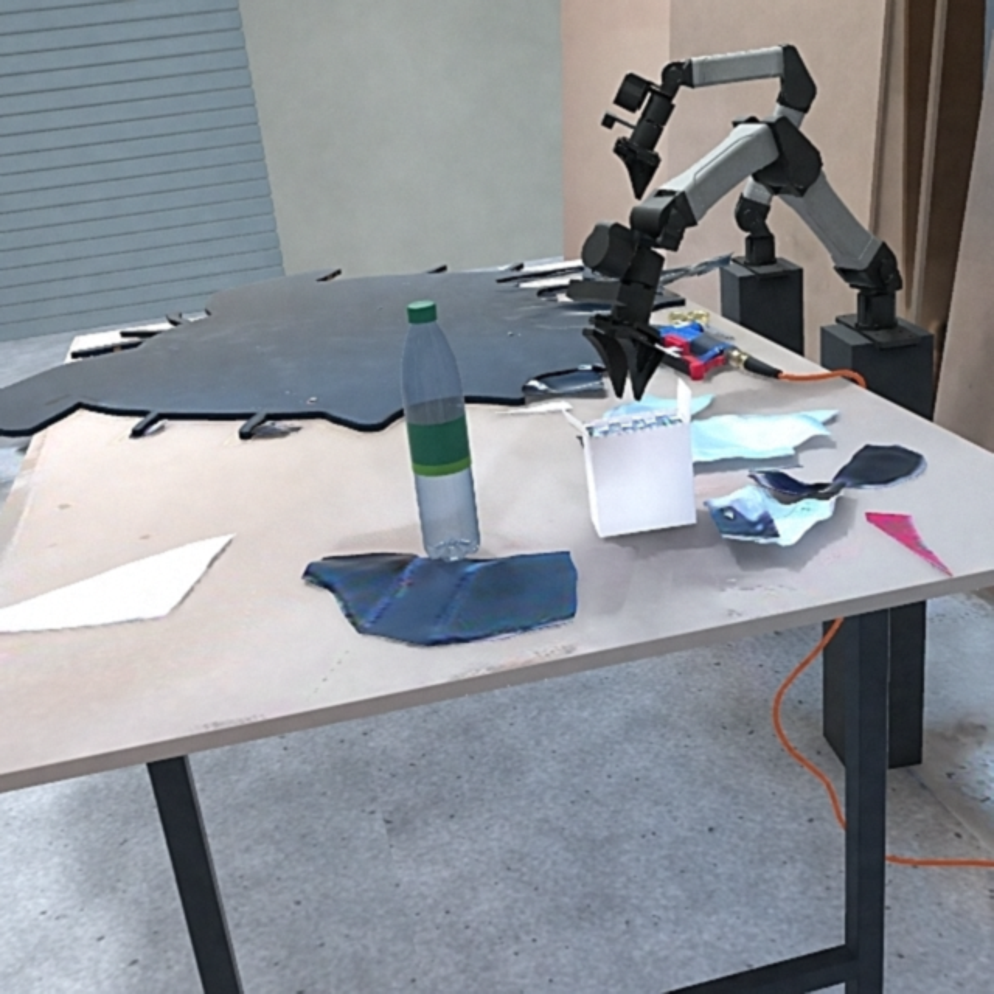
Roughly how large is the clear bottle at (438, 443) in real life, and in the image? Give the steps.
Real size ≈ 26.1 cm
Opposite edges: (423, 323), (453, 560)
Size in the image = √((453 − 423)² + (560 − 323)²) = 239 px
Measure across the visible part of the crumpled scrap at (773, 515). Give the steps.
Real size ≈ 11.8 cm
Opposite edges: (709, 508), (816, 521)
Size in the image = √((816 − 709)² + (521 − 508)²) = 108 px
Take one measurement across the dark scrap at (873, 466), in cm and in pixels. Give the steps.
Real size ≈ 9.6 cm
Opposite edges: (843, 466), (927, 466)
Size in the image = 927 − 843 = 84 px
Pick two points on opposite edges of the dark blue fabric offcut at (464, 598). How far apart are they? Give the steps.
Real size ≈ 25.4 cm
Opposite edges: (335, 600), (575, 598)
Size in the image = √((575 − 335)² + (600 − 598)²) = 240 px
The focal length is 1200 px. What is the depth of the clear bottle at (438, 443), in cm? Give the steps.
Distance from the camera = focal length × real size / size in the image = 1200 × 26.1 / 239 = 131.0 cm
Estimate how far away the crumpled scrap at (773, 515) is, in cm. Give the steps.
Distance from the camera = focal length × real size / size in the image = 1200 × 11.8 / 108 = 131.1 cm
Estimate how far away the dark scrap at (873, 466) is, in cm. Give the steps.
Distance from the camera = focal length × real size / size in the image = 1200 × 9.6 / 84 = 137.1 cm
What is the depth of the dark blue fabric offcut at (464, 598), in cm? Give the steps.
Distance from the camera = focal length × real size / size in the image = 1200 × 25.4 / 240 = 127.0 cm
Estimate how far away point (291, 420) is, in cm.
189.0
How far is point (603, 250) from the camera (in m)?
1.659
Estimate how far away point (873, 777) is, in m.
1.512
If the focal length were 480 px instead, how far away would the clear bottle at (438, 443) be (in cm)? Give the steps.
Distance from the camera = focal length × real size / size in the image = 480 × 26.1 / 239 = 52.4 cm
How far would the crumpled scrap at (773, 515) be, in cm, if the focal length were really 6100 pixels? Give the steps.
Distance from the camera = focal length × real size / size in the image = 6100 × 11.8 / 108 = 666.5 cm
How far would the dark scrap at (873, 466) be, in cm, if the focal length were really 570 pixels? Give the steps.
Distance from the camera = focal length × real size / size in the image = 570 × 9.6 / 84 = 65.1 cm
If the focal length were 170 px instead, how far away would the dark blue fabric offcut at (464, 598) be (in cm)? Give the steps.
Distance from the camera = focal length × real size / size in the image = 170 × 25.4 / 240 = 18.0 cm
